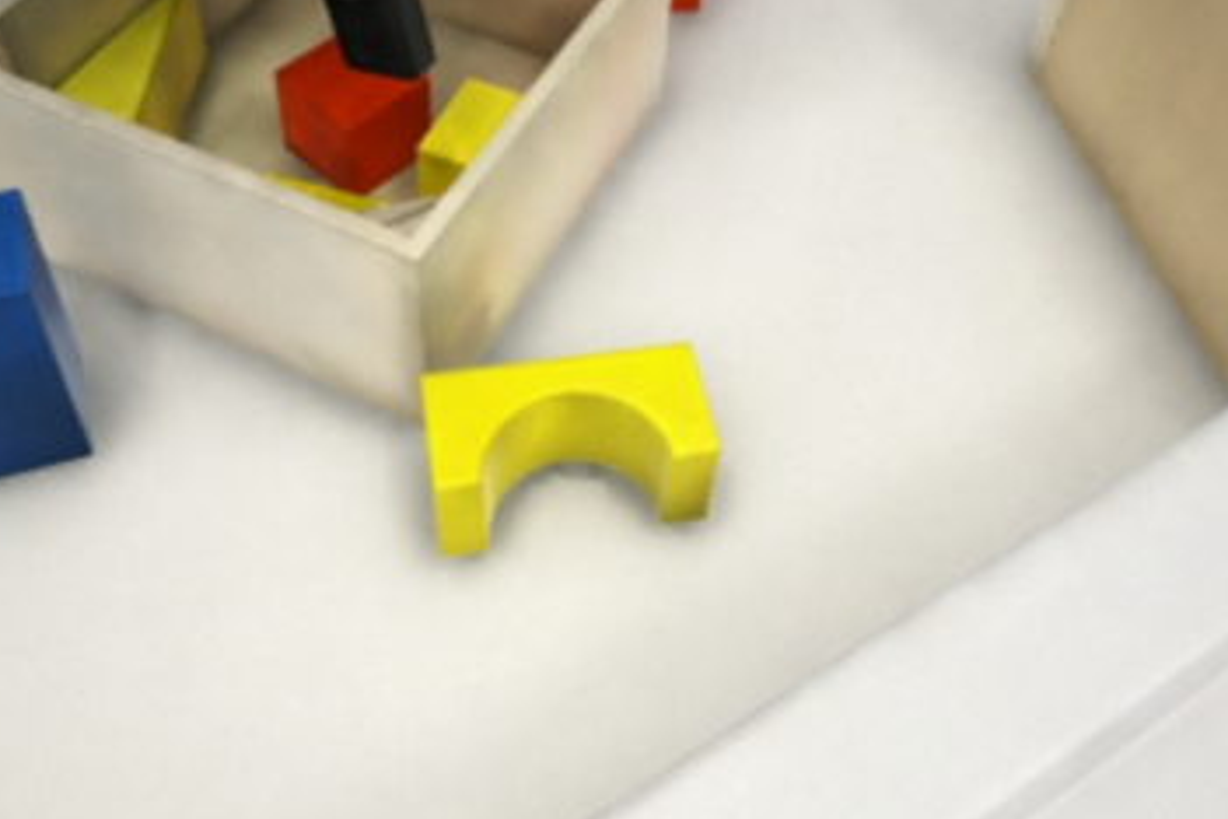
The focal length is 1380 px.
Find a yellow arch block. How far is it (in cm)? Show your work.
Pixel: (600, 400)
Edge pixels: (430, 466), (716, 430)
Size in pixels = sqrt((716 - 430)^2 + (466 - 430)^2) = 288 px
True size: about 6.0 cm
Depth = focal length * true size / size in pixels = 1380 * 6.0 / 288 = 28.8 cm
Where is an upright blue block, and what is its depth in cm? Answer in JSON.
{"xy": [12, 376], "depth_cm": 28.7}
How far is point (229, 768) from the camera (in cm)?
26.9
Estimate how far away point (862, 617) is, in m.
0.295
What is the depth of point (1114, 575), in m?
0.169
